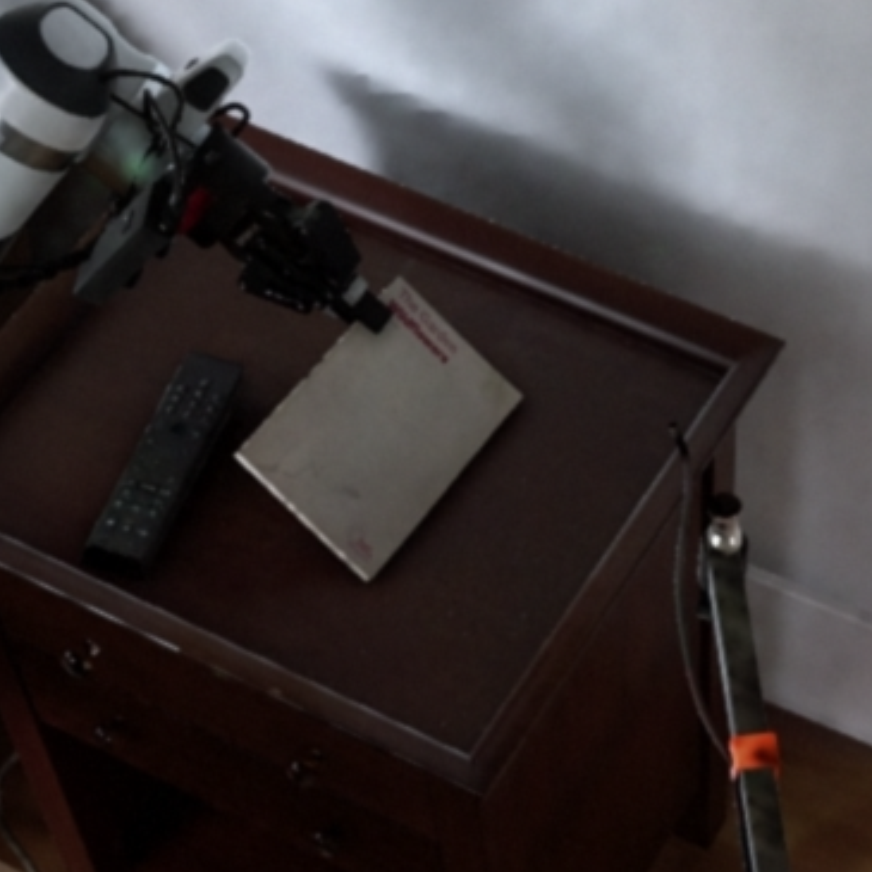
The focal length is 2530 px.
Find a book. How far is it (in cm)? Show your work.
Pixel: (364, 476)
Edge pixels: (315, 368), (446, 487)
Size in the image = √((446 − 315)² + (487 − 368)²) = 177 px
True size ≈ 12.3 cm
Depth = focal length × true size ÷ size in the image = 2530 × 12.3 ÷ 177 = 175.8 cm
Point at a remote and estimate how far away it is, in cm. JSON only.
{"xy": [130, 529], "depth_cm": 173.3}
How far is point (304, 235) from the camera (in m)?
1.698
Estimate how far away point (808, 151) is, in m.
1.844
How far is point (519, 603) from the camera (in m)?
1.720
